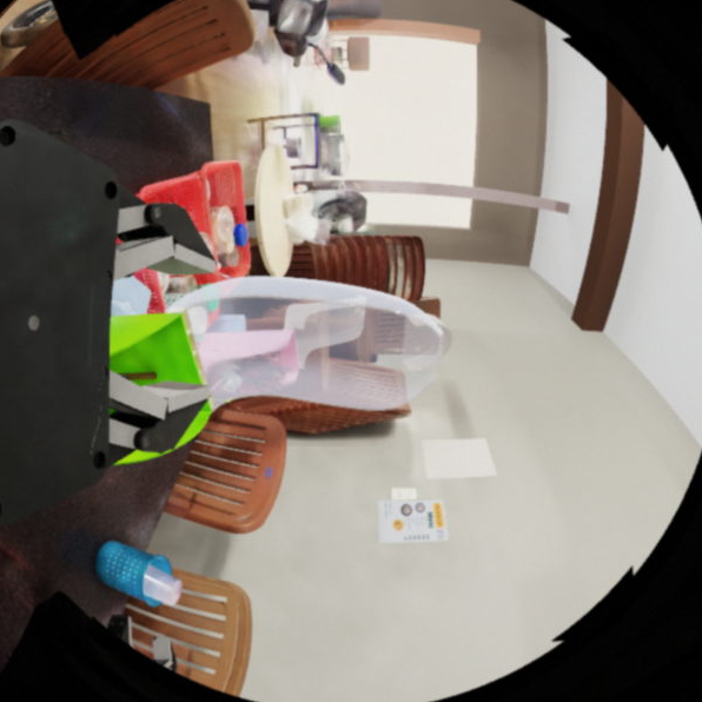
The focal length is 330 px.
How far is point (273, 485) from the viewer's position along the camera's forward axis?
0.783 meters

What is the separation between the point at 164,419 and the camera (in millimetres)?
115

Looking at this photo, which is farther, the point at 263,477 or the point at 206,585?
the point at 263,477

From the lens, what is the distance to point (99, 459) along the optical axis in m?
0.067

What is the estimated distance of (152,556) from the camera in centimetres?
38.6

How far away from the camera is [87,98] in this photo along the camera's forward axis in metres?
0.285

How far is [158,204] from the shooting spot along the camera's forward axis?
3.93 inches

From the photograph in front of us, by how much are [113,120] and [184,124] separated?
25.8cm

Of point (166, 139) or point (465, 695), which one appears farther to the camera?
point (166, 139)

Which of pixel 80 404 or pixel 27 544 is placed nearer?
pixel 80 404

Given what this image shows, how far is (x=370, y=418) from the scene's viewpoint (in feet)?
5.184

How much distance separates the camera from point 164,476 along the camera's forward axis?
1.954 feet

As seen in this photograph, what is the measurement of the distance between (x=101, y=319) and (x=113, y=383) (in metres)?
0.029

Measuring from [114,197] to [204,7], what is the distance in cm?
63.4

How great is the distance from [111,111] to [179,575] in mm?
932

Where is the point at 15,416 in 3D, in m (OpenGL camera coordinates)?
(-0.064, -0.012, -0.040)

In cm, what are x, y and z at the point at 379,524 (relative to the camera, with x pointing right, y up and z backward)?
(12.6, -74.4, -129.9)
